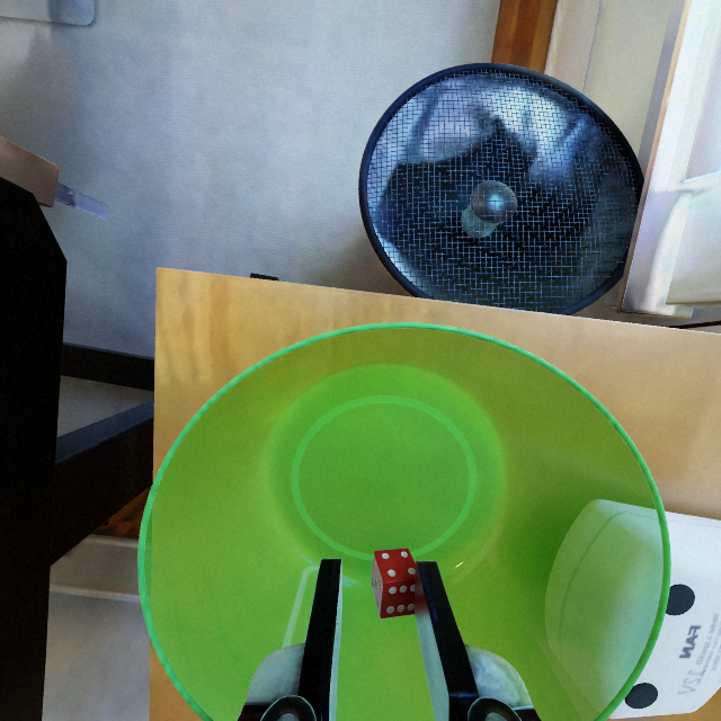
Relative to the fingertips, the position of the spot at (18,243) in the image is higher.
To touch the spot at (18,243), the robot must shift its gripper 22.5 cm to the left, 14.1 cm up and 10.3 cm forward.
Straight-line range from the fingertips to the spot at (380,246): 37.3 cm.
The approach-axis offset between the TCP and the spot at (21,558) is 11.3 cm.
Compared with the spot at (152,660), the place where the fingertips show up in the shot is higher.
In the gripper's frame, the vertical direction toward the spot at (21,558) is down.
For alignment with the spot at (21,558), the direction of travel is left.
